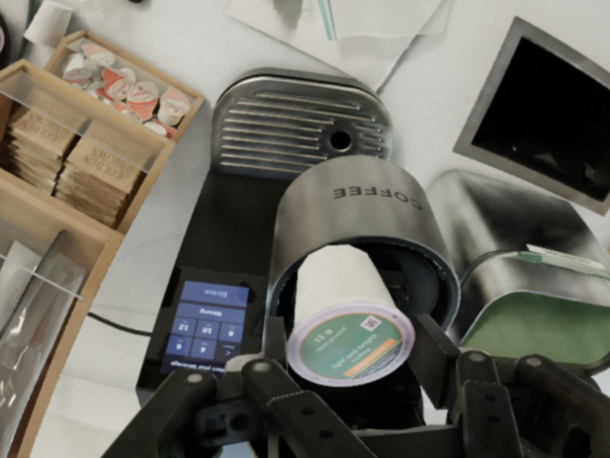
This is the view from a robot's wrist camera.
<question>Is the spot at 234,416 farther from the camera than the drip plate at 315,127, or is it the other way around? Tell me briefly.</question>
<answer>That's the drip plate at 315,127.</answer>
<question>In three-dimensional space, how far apart are the spot at 234,416 and the drip plate at 315,127? Use cm. Tell me briefly.</question>
<answer>Close to 37.6 centimetres.</answer>
<question>What's the camera depth reading for the spot at 385,266? Use cm. Tell me briefly.</question>
<answer>23.8 centimetres, roughly.</answer>
<question>How far from the camera would you say the spot at 579,412 is? Use cm. Tell me briefly.</question>
<answer>Approximately 9.3 centimetres.</answer>
<question>Which of the spot at 166,318 or the spot at 205,390 is the shorter distance from the camera? Tell me briefly.</question>
<answer>The spot at 205,390, by the look of it.</answer>
<question>Distance from camera: which is greater, the spot at 423,442 or the spot at 452,317? Tell me briefly.</question>
<answer>The spot at 452,317 is more distant.</answer>
<question>Could you tell me how far apart the spot at 579,412 and the spot at 166,318 really are? Use cm. Tell me briefly.</question>
<answer>~27.6 centimetres</answer>
